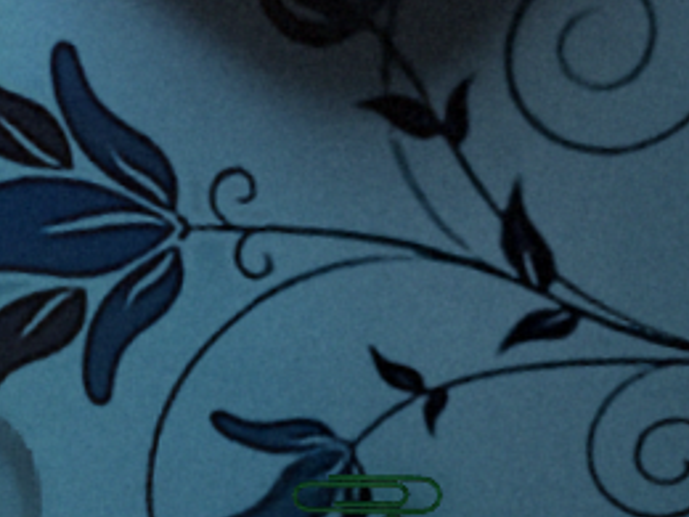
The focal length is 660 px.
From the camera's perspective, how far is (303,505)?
13.8 cm

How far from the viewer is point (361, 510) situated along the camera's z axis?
136 millimetres

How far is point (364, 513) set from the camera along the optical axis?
0.136 m

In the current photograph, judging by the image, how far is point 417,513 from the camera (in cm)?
13.5

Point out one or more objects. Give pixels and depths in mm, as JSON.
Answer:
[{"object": "green paper clip", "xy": [319, 483], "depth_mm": 136}]
